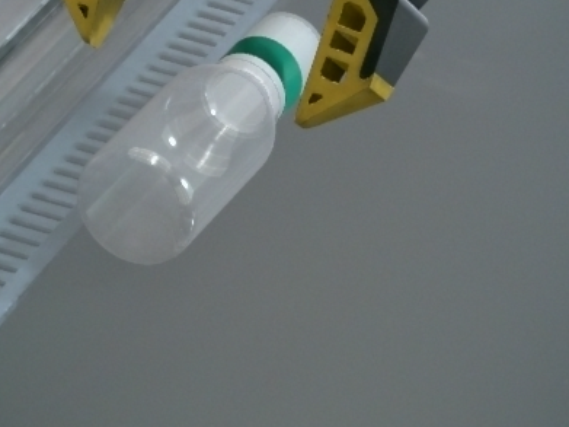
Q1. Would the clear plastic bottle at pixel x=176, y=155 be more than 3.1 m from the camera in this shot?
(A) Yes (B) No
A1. (B)

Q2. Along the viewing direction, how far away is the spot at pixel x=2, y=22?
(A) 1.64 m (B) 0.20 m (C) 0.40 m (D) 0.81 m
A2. (A)

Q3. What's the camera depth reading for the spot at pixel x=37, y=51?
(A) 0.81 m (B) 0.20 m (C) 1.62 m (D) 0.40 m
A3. (C)

